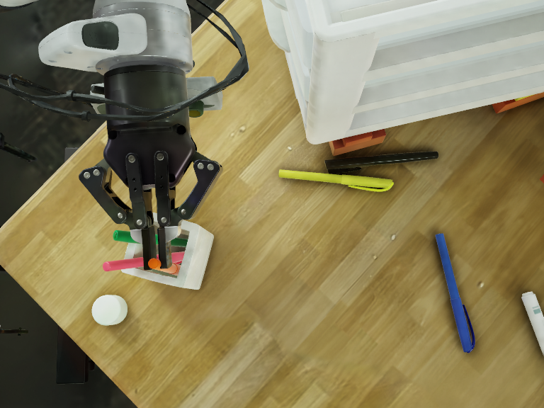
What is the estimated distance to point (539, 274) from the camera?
0.639m

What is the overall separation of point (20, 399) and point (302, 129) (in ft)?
3.712

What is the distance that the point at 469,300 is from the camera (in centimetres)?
63.8

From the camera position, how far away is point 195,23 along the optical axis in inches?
60.56

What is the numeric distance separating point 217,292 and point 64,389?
93.3 cm

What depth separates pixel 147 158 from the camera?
1.641ft

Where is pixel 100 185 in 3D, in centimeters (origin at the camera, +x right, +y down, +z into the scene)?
(-15.5, -1.7, 49.9)

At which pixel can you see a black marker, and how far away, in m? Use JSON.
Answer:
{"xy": [367, 161], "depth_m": 0.660}

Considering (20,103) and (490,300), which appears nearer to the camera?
(490,300)

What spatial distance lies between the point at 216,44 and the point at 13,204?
100.7 cm

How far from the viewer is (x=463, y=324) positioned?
0.622 meters

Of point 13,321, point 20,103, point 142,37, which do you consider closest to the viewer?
point 142,37

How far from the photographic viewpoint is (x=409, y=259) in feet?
2.130

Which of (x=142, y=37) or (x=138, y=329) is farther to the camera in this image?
(x=138, y=329)

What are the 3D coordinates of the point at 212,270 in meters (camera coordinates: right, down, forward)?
(-0.071, 0.080, 0.659)

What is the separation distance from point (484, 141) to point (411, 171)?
9.6 cm

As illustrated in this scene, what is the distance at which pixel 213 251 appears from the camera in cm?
66.3

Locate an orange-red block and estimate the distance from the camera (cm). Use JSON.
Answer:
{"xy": [340, 146], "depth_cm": 64.3}

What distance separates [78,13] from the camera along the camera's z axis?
1.562 meters
